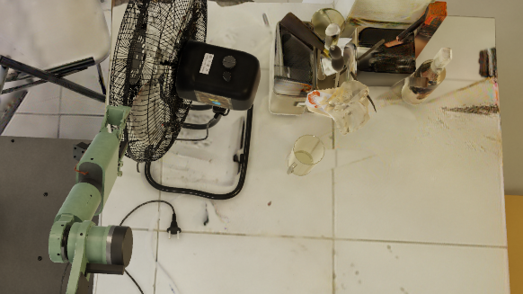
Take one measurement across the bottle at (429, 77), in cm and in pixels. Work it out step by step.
True size ≈ 5.9 cm
Edges: (418, 66), (438, 85)
Size in the image = √((438 - 418)² + (85 - 66)²) = 28 px
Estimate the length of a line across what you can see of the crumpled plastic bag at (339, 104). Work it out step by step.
True size ≈ 9.7 cm
Edges: (335, 89), (347, 133)
Size in the image = √((347 - 335)² + (133 - 89)²) = 46 px
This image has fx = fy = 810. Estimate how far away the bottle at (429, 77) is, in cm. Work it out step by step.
Depth = focal length × true size / size in the image = 810 × 5.9 / 28 = 170.7 cm
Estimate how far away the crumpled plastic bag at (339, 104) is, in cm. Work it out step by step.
Depth = focal length × true size / size in the image = 810 × 9.7 / 46 = 170.8 cm
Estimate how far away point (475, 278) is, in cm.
181.7
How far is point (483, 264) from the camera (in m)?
1.825
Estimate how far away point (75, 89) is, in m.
2.488
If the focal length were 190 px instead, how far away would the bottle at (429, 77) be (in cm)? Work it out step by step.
Depth = focal length × true size / size in the image = 190 × 5.9 / 28 = 40.0 cm
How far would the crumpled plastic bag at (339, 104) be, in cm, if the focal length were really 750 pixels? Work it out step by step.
Depth = focal length × true size / size in the image = 750 × 9.7 / 46 = 158.2 cm
